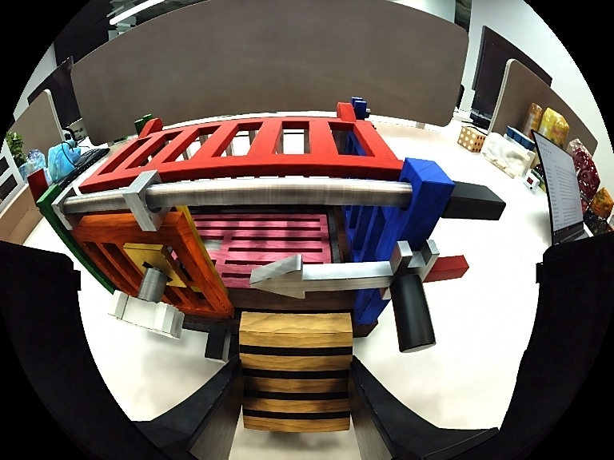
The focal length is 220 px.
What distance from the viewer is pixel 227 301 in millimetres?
121

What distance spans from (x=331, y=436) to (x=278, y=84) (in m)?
0.608

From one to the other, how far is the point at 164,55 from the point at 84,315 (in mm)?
587

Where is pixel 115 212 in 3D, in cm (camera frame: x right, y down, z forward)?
(-9.2, -0.9, 7.6)

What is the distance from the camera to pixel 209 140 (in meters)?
0.106

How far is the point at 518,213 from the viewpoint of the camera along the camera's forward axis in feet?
0.882

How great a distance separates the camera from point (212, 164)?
84mm

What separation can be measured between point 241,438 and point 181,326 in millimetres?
97

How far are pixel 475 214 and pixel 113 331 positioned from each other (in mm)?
267

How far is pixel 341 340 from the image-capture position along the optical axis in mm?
96

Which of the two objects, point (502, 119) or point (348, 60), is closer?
point (348, 60)

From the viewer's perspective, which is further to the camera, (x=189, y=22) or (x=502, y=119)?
(x=502, y=119)

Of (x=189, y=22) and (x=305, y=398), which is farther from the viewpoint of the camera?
(x=189, y=22)

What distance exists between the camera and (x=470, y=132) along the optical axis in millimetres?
428

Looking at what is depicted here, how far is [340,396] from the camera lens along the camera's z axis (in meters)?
0.086

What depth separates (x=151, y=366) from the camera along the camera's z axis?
0.383 ft

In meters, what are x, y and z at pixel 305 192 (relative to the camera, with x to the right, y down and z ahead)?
(0.000, -0.011, 0.060)
